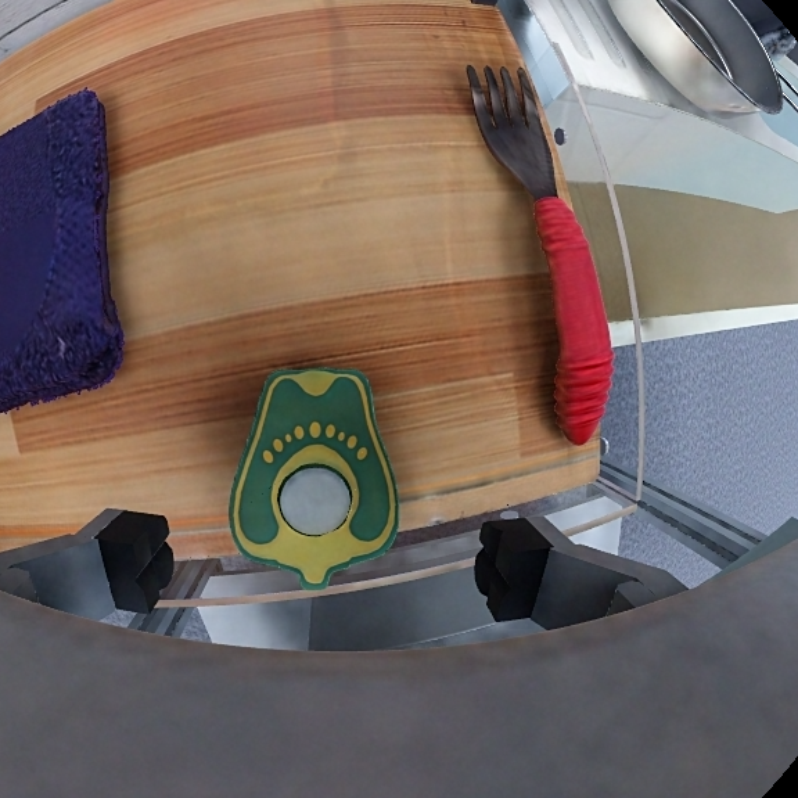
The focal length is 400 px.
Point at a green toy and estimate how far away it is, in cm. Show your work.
Pixel: (333, 514)
Endpoints: (234, 478), (394, 478)
Size in pixels = 394 - 234 = 160 px
Real size ≈ 4.2 cm
Distance = focal length · real size / size in pixels = 400 · 4.2 / 160 = 10.5 cm
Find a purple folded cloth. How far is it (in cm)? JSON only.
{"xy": [22, 227], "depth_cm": 9.9}
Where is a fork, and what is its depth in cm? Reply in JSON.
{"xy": [522, 143], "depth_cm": 10.6}
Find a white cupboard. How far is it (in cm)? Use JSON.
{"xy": [746, 319], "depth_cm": 19.3}
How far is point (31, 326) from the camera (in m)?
0.10
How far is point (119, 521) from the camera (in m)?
0.07
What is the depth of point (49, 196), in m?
0.10
